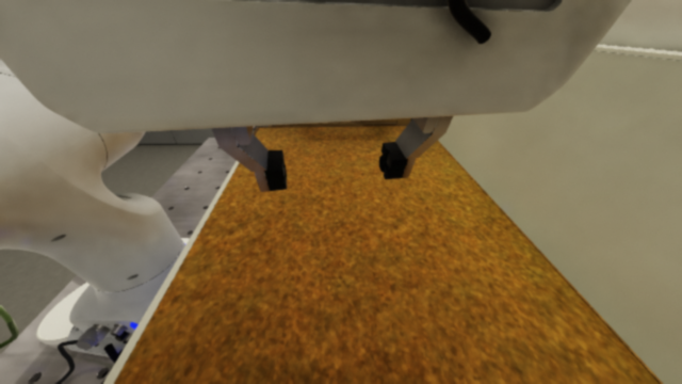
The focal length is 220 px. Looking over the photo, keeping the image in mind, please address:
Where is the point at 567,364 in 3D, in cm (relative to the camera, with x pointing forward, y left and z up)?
(20.3, -20.8, -15.8)

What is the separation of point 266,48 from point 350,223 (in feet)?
0.936

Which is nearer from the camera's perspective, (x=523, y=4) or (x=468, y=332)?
(x=523, y=4)

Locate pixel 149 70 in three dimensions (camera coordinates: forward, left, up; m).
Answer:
(0.067, 0.058, 0.037)

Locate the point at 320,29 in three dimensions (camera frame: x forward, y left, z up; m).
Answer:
(0.068, 0.006, 0.050)

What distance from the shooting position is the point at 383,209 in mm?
363

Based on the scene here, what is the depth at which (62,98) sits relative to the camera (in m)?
0.068

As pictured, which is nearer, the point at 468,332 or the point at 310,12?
the point at 310,12

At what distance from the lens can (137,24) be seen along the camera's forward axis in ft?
0.196

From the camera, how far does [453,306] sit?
0.241 meters

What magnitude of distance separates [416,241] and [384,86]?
0.880ft

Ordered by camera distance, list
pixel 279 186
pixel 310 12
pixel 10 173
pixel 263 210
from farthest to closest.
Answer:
pixel 263 210
pixel 10 173
pixel 279 186
pixel 310 12

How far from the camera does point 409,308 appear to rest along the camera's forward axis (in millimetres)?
238

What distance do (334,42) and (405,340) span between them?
0.248 meters

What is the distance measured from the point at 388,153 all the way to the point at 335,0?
8.1 centimetres

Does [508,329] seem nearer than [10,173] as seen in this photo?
No

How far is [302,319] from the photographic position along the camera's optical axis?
0.744 ft

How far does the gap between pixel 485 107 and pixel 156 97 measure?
12.9cm

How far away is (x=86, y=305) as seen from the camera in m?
0.325

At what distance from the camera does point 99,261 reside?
0.829 feet

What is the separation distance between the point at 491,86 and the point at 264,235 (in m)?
0.299

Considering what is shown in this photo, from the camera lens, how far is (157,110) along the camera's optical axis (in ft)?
0.247

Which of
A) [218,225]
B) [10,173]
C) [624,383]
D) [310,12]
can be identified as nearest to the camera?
[310,12]
